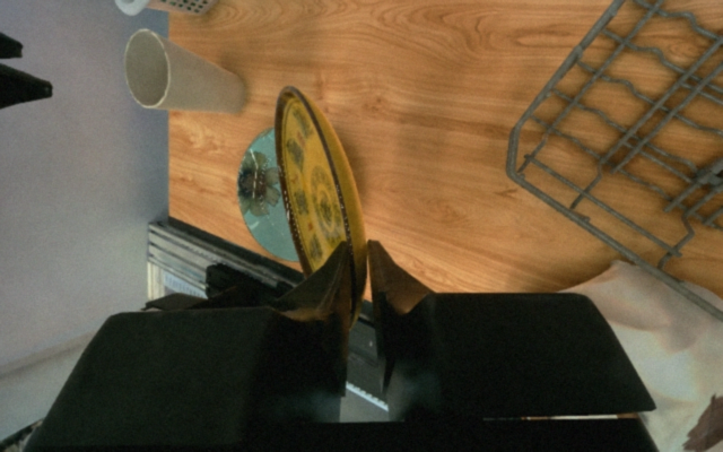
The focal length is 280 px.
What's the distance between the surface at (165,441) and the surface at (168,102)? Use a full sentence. Measured in 3D, the distance from the surface at (165,441) to the surface at (168,102) is 42.5 cm.
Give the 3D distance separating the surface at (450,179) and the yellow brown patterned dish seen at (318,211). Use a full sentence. The yellow brown patterned dish seen at (318,211) lies at a distance from the surface at (450,179) of about 20.3 cm.
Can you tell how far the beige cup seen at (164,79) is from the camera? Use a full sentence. The range from the camera to the beige cup seen at (164,79) is 39.0 cm.
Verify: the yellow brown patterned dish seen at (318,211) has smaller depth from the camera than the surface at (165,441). no
